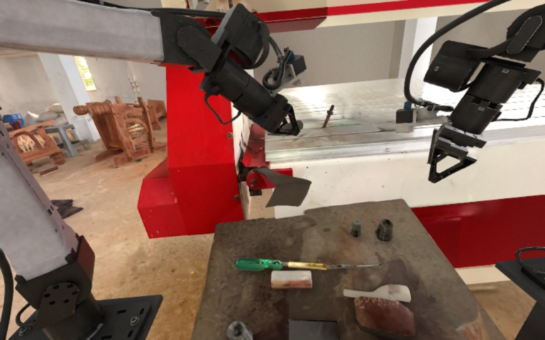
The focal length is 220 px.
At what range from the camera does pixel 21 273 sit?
10.65 inches

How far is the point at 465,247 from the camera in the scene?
1.025 meters

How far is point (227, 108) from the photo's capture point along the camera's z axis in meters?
0.682

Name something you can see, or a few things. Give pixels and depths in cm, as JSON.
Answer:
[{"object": "green handled screwdriver", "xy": [249, 262], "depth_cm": 56.6}, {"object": "dark grey curved strip", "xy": [297, 189], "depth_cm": 53.8}, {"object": "reddish-brown block", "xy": [374, 309], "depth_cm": 45.8}, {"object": "whitish rectangular block", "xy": [282, 276], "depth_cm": 53.0}, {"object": "ribbed tapered cylinder", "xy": [386, 230], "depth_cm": 58.3}]

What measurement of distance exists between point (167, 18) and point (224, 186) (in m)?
0.478

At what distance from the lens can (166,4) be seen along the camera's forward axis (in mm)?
695

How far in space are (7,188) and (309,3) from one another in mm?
827

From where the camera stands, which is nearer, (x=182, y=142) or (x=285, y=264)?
(x=285, y=264)

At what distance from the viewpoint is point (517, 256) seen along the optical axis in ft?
1.273

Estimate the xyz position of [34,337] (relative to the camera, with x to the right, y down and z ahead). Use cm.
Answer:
(-37.1, 26.1, 34.8)

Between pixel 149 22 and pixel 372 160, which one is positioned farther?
pixel 372 160

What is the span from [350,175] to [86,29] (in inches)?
24.97

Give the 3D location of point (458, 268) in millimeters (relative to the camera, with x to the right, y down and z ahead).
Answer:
(898, 474, 1076)

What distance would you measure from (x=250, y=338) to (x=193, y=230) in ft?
1.312

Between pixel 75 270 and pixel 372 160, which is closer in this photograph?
pixel 75 270

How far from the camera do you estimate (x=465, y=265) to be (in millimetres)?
1070

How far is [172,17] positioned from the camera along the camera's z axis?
277mm

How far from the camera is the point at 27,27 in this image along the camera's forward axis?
0.221 metres
